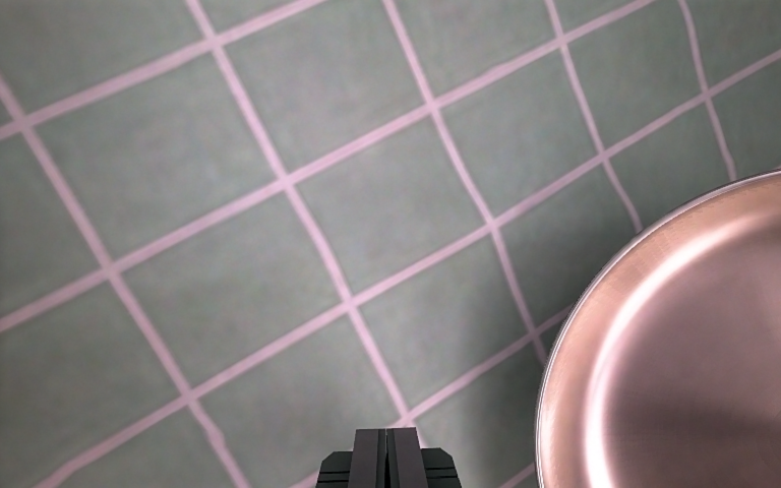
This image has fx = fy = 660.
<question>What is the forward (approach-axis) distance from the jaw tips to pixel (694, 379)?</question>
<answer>2.9 centimetres</answer>
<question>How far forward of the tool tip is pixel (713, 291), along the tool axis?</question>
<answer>2.8 centimetres</answer>
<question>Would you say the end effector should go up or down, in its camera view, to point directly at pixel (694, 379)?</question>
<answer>up</answer>
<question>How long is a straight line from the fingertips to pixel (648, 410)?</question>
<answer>7.7 centimetres</answer>
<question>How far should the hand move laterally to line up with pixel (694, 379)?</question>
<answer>8.1 centimetres right</answer>
